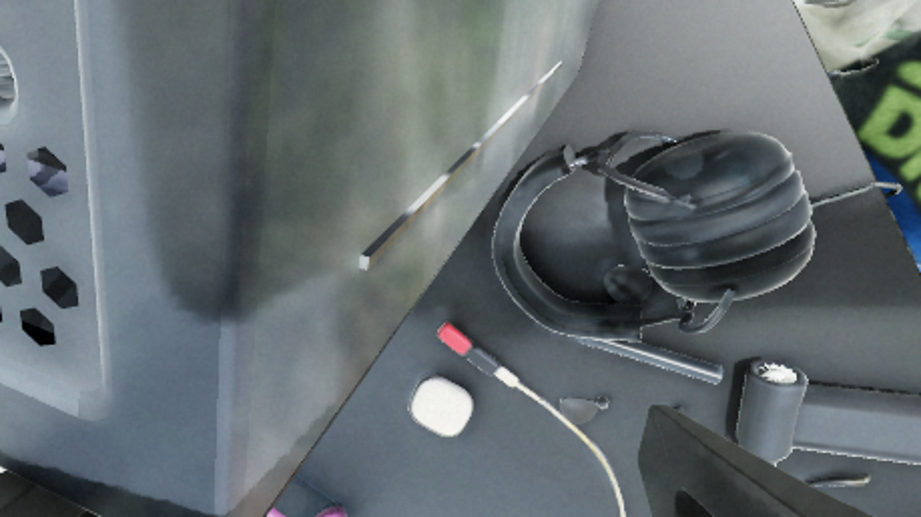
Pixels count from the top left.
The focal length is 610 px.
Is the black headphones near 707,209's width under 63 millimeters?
no
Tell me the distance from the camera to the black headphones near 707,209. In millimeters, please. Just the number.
373
